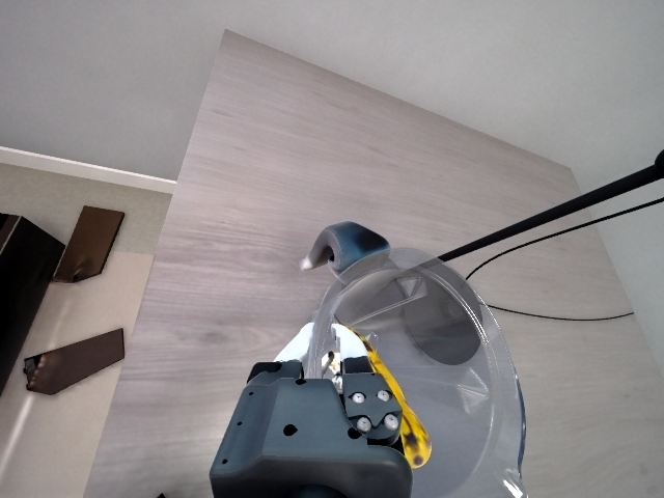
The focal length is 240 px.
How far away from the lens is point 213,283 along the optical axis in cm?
32.7

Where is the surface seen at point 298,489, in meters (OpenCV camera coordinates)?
(-0.011, 0.076, 0.077)

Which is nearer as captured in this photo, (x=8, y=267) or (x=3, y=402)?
(x=8, y=267)

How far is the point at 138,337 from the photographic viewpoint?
28.0cm

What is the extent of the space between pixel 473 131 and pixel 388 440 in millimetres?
866

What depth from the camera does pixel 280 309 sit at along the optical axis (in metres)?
0.347

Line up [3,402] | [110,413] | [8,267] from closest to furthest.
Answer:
[110,413] < [8,267] < [3,402]

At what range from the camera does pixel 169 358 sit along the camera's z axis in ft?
0.930

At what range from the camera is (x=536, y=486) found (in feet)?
1.303

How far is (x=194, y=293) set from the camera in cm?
31.6

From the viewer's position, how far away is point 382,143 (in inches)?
21.79

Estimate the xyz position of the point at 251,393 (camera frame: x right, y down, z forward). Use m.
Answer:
(-0.035, 0.063, 0.105)

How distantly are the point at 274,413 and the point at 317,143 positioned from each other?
0.479 metres

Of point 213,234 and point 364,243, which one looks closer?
point 364,243

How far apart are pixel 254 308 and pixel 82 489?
93.5 centimetres

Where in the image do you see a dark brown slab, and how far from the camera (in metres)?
(78, 360), 0.773 metres

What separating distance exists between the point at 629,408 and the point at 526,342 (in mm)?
318

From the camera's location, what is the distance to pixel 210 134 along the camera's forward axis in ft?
1.324
